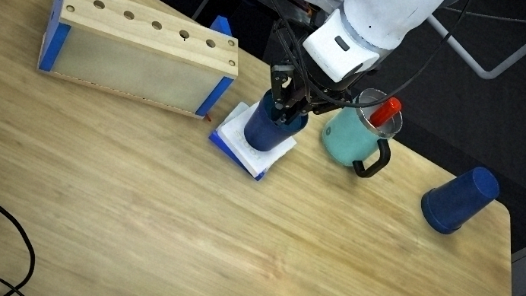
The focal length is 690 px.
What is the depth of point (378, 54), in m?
0.84
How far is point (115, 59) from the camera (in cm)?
93.4
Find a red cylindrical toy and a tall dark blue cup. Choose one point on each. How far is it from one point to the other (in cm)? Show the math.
Red cylindrical toy: at (386, 108), depth ≈ 109.3 cm
Tall dark blue cup: at (458, 205), depth ≈ 115.9 cm
Difference in the image plane ≈ 20.5 cm
Depth difference = 115.9 - 109.3 = 6.6 cm
Straight-line distance = √(difference in the image plane² + depth difference²) = √(20.5² + 6.6²) = 21.5 cm
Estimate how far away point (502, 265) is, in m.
1.25
